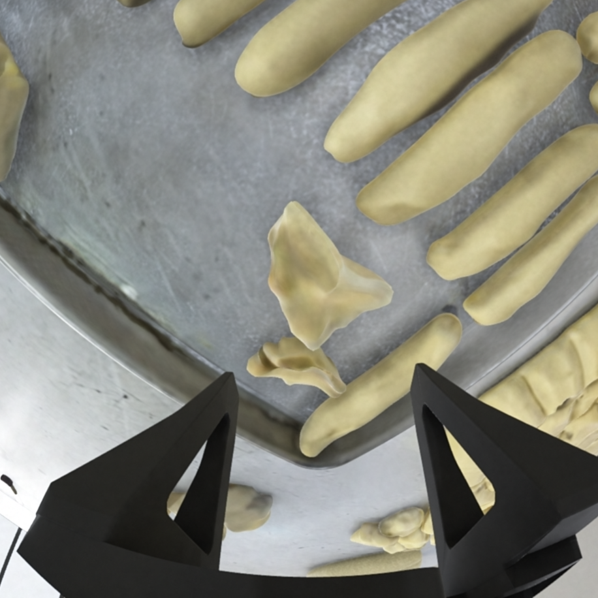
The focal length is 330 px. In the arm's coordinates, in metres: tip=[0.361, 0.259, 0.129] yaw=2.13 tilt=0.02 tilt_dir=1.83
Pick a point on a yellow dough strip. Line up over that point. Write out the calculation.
Yellow dough strip: at (339, 416)
Where the gripper would land: (319, 319)
Error right in the picture ≈ 0.013 m
Error up in the picture ≈ -0.091 m
Picture right, in the arm's axes = (cos(yaw), sin(yaw)) = (cos(2.13), sin(2.13)) = (-0.531, 0.848)
Picture up, in the arm's axes = (-sin(yaw), cos(yaw)) = (-0.848, -0.531)
Move = error right × picture right + error up × picture up = 0.013 × (-0.531, 0.848) + (-0.091) × (-0.848, -0.531) = (0.070, 0.059) m
New position = tip + move = (0.361, 0.259) + (0.070, 0.059) = (0.431, 0.318) m
Length of the move = √(0.070² + 0.059²) = 0.092 m
Lined up to begin with (within 0.02 m)? 0.092 ≥ 0.02, so no
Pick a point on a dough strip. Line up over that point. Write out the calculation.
Dough strip: at (468, 135)
Where the gripper would land: (319, 319)
Error right in the picture ≈ 0.066 m
Error up in the picture ≈ 0.083 m
Picture right, in the arm's axes = (cos(yaw), sin(yaw)) = (cos(2.13), sin(2.13)) = (-0.531, 0.848)
Picture up, in the arm's axes = (-sin(yaw), cos(yaw)) = (-0.848, -0.531)
Move = error right × picture right + error up × picture up = 0.066 × (-0.531, 0.848) + 0.083 × (-0.848, -0.531) = (-0.105, 0.012) m
New position = tip + move = (0.361, 0.259) + (-0.105, 0.012) = (0.256, 0.271) m
Length of the move = √((-0.105)² + 0.012²) = 0.106 m
Lined up to begin with (within 0.02 m)? 0.106 ≥ 0.02, so no
